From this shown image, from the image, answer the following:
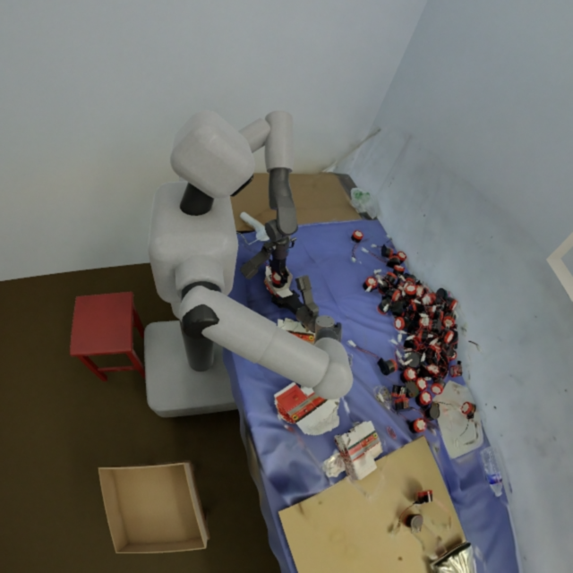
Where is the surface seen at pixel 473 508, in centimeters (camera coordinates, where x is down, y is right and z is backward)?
(87.1, 73.1, -70.2)

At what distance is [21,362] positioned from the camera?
4.017 feet

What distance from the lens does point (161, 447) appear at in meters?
1.252

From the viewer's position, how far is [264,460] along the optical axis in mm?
731

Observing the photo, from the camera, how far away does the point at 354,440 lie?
0.761 meters

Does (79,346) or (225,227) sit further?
(79,346)

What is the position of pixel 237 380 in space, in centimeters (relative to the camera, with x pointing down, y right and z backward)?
(30.3, -15.6, -87.1)

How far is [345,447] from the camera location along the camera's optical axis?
74.3 cm

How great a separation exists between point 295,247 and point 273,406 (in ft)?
2.293

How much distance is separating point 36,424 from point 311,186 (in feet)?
7.137

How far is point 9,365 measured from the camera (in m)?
1.174

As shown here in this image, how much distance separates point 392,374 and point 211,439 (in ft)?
3.299

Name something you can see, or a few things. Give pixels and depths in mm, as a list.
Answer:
- white sheet [474,438]: 885 mm
- clear water bottle [490,455]: 798 mm
- open cardboard box [131,495]: 711 mm

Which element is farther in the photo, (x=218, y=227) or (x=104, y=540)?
(x=104, y=540)

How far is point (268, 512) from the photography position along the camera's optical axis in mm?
667

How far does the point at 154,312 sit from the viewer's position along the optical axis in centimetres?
170.1

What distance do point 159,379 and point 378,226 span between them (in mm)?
1399

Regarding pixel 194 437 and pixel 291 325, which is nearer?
pixel 291 325
